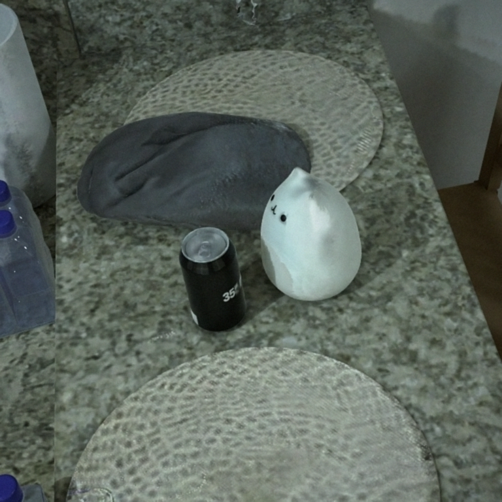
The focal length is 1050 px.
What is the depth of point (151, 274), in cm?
132.6
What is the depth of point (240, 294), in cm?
122.2
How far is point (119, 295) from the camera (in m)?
1.307
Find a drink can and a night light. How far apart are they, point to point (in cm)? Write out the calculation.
Drink can: at (221, 283), depth ~ 118.4 cm
Night light: at (297, 220), depth ~ 118.5 cm
Gap across the image ~ 11.1 cm
Depth gap = 118.5 - 118.4 = 0.1 cm
Total distance = sqrt(gap across the image**2 + depth gap**2) = sqrt(11.1**2 + 0.1**2) = 11.1 cm
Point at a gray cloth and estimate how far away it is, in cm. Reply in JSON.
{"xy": [207, 172], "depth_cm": 134.8}
